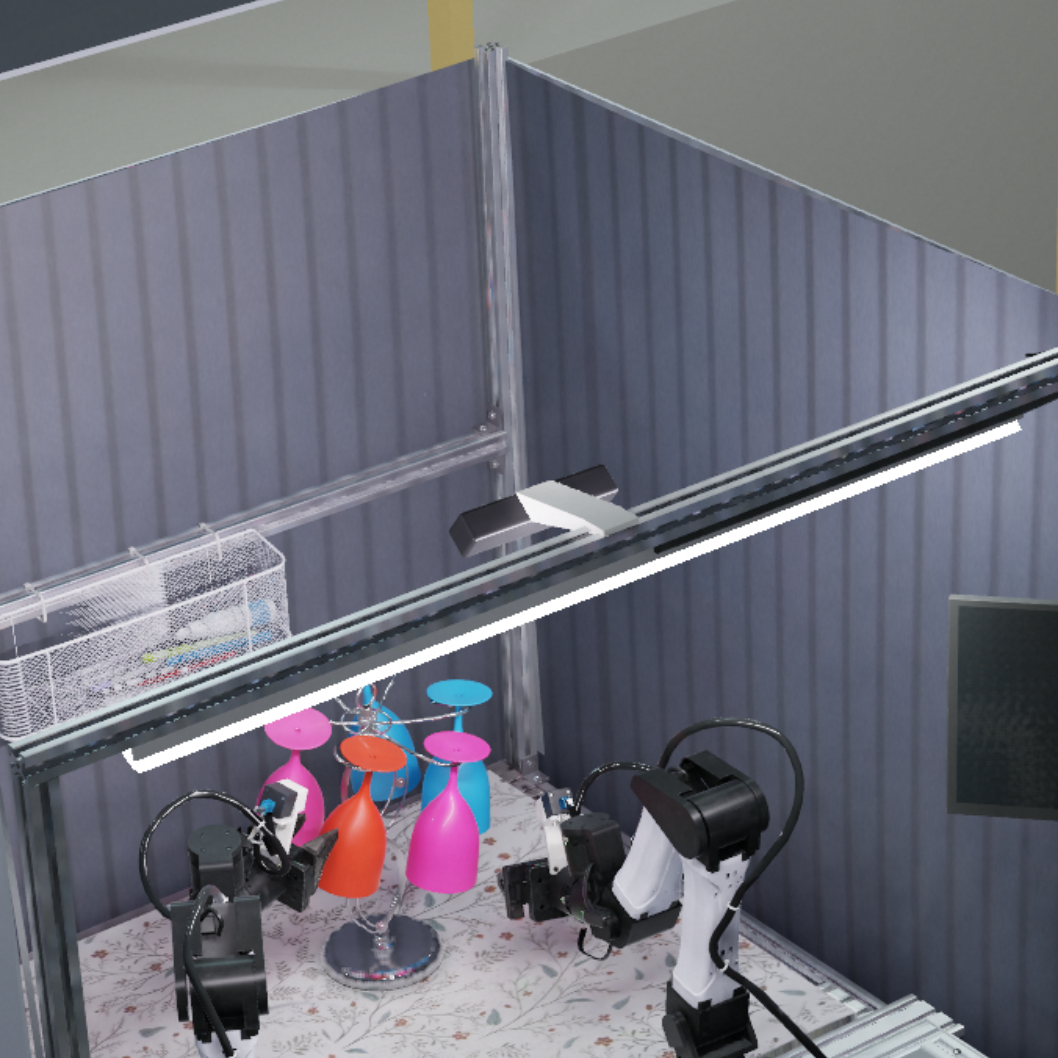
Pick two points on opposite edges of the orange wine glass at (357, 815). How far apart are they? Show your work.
Actual span ≈ 18.3 cm
Edge pixels: (340, 896), (375, 737)
Span in pixels = sqrt((375 - 340)^2 + (896 - 737)^2) = 163 px
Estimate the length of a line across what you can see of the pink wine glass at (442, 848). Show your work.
Actual span ≈ 11.6 cm
Edge pixels: (442, 791), (442, 893)
Span in pixels = 893 - 791 = 102 px
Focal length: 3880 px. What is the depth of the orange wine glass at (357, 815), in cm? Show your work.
Depth = focal length * actual span / span in pixels = 3880 * 18.3 / 163 = 435.6 cm
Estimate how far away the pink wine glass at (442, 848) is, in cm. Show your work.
Depth = focal length * actual span / span in pixels = 3880 * 11.6 / 102 = 441.3 cm
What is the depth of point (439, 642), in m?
3.439
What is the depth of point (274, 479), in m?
4.617
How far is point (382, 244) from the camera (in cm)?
457.6
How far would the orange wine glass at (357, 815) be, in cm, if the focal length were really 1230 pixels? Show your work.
Depth = focal length * actual span / span in pixels = 1230 * 18.3 / 163 = 138.1 cm
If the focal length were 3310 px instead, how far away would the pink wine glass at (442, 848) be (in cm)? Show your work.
Depth = focal length * actual span / span in pixels = 3310 * 11.6 / 102 = 376.4 cm
